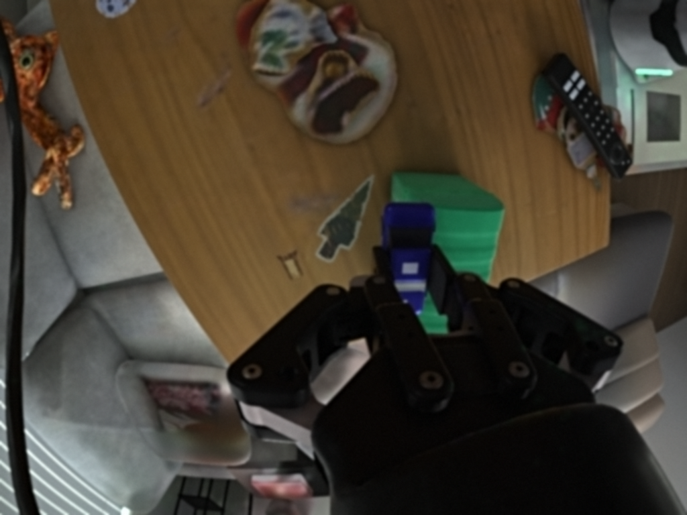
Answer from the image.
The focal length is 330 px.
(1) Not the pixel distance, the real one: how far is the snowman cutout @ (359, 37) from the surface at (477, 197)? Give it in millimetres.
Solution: 155 mm
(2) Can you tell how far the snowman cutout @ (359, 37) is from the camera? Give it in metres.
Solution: 0.220 m
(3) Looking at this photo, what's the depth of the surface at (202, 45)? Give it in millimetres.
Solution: 216 mm
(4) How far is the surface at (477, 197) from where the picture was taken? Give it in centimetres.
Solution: 21.2 cm
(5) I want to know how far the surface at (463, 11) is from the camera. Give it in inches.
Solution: 8.3 in
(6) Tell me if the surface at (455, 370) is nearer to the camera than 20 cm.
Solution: yes
